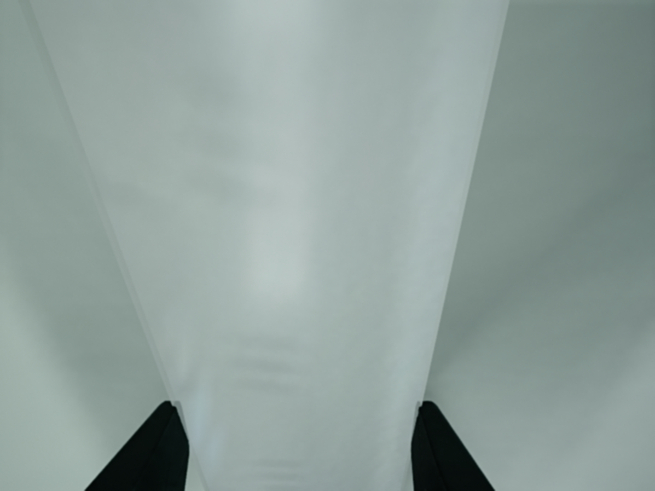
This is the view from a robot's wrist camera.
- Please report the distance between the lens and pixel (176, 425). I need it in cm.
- 10.0 cm.
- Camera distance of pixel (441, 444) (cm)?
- 8.9 cm from the camera.
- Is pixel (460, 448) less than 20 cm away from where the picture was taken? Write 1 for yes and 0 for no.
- 1
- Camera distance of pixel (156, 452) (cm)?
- Somewhere near 8.9 cm.
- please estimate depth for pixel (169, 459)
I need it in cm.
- Its depth is about 9.6 cm.
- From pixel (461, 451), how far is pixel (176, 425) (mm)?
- I'd say 48 mm.
